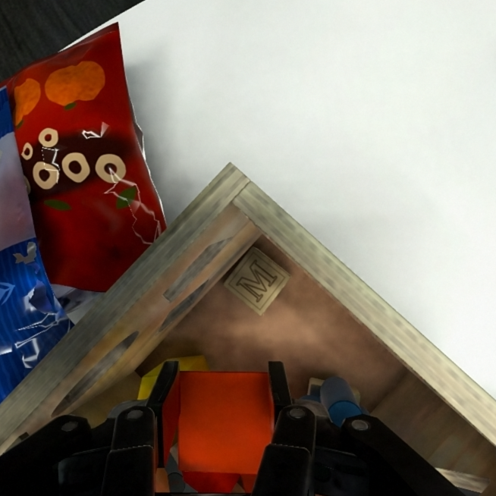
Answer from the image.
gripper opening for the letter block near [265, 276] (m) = 0.028
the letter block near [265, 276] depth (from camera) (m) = 0.234
